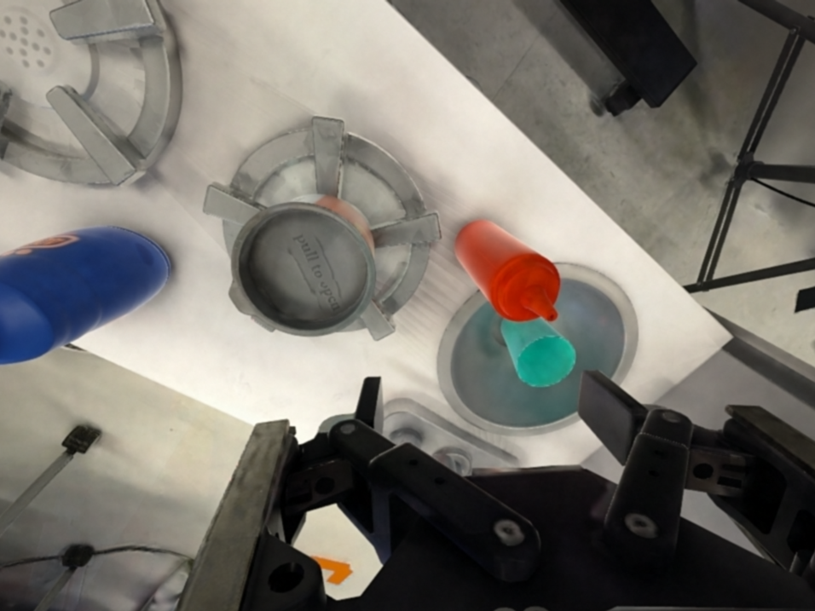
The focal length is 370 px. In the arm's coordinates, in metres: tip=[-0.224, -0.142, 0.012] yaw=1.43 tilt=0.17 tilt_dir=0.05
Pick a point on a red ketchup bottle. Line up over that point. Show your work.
Red ketchup bottle: pixel (487, 240)
Spot straight below the gripper: (444, 291)
Gap right in the image ≈ 0.017 m
Gap up in the image ≈ 0.049 m
Image right, in the arm's axes = (cos(yaw), sin(yaw)) = (cos(1.43), sin(1.43)) = (0.140, 0.990)
Image up, in the arm's axes = (-sin(yaw), cos(yaw)) = (-0.990, 0.140)
Move = gap right × image right + gap up × image up = 0.017 × (0.140, 0.990) + 0.049 × (-0.990, 0.140) = (-0.046, 0.024) m
Target = tip + move = (-0.224, -0.142) + (-0.046, 0.024) = (-0.270, -0.118) m
Distance to move = √((-0.046)² + 0.024²) = 0.052 m
Lined up before the move (within 0.02 m)? 0.052 ≥ 0.02, so no
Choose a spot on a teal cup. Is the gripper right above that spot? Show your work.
Teal cup: pixel (536, 337)
Spot straight below the gripper: (444, 291)
Gap right in the image ≈ 0.073 m
Gap up in the image ≈ -0.039 m
Image right, in the arm's axes = (cos(yaw), sin(yaw)) = (cos(1.43), sin(1.43)) = (0.140, 0.990)
Image up, in the arm's axes = (-sin(yaw), cos(yaw)) = (-0.990, 0.140)
Move = gap right × image right + gap up × image up = 0.073 × (0.140, 0.990) + (-0.039) × (-0.990, 0.140) = (0.049, 0.067) m
Target = tip + move = (-0.224, -0.142) + (0.049, 0.067) = (-0.175, -0.075) m
Distance to move = √(0.049² + 0.067²) = 0.083 m
Lined up (within 0.02 m)? 0.083 ≥ 0.02, so no
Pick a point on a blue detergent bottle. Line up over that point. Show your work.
Blue detergent bottle: pixel (50, 281)
Spot straight below the gripper: (444, 291)
Gap right in the image ≈ -0.194 m
Gap up in the image ≈ 0.044 m
Image right, in the arm's axes = (cos(yaw), sin(yaw)) = (cos(1.43), sin(1.43)) = (0.140, 0.990)
Image up, in the arm's axes = (-sin(yaw), cos(yaw)) = (-0.990, 0.140)
Move = gap right × image right + gap up × image up = -0.194 × (0.140, 0.990) + 0.044 × (-0.990, 0.140) = (-0.071, -0.186) m
Target = tip + move = (-0.224, -0.142) + (-0.071, -0.186) = (-0.295, -0.328) m
Distance to move = √((-0.071)² + (-0.186)²) = 0.199 m
Lined up before the move (within 0.02 m)? 0.199 ≥ 0.02, so no
